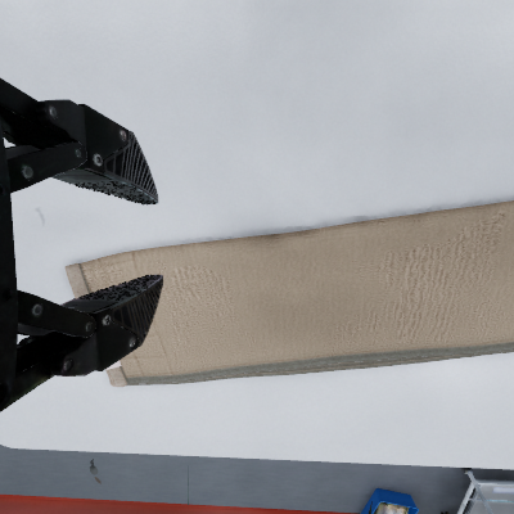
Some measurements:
Question: How far left/right must the TCP travel to sit in line with pixel (413,32)? Spell it out.
Answer: right: seven inches

Question: To point my fingers straight at pixel (94,13), up or down in my image?
Answer: up

Question: For alignment with pixel (357,140), what lateral step should the arm take? Spell it out.
Answer: right: six inches

Question: Looking down the gripper's axis, how far ahead of the tips is pixel (357,140)? Spell it out.
Answer: three inches

Question: Forward distance along the gripper's pointing direction, fingertips to pixel (413,32)? Spell it out.
Answer: three inches

Question: Pixel (94,13), relative to the gripper: left side or right side?
Answer: left

